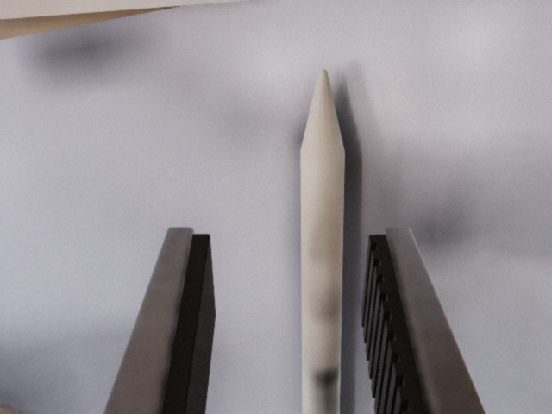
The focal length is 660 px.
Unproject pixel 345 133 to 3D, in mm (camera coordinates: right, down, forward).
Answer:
(15, -16, 139)

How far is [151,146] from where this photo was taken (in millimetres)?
150

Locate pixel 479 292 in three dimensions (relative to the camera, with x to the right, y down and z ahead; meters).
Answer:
(0.045, 0.019, 0.147)

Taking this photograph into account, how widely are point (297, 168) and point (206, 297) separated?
4.4 centimetres

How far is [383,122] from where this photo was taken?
5.38 inches

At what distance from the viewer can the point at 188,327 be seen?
9.7 cm

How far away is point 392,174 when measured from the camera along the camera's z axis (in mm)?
141

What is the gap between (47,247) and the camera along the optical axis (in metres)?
0.167

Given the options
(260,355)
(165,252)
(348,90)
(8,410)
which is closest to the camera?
(165,252)

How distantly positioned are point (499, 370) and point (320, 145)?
7.0 centimetres

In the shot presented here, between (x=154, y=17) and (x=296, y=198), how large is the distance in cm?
4.9

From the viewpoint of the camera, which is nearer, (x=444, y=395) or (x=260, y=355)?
(x=444, y=395)

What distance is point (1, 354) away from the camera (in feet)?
0.607

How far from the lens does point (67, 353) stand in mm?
180

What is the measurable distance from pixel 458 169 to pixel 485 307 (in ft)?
0.109

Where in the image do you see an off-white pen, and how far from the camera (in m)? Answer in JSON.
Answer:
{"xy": [326, 373], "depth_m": 0.153}

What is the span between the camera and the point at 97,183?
0.157 metres

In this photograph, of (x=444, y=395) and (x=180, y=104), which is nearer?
(x=444, y=395)
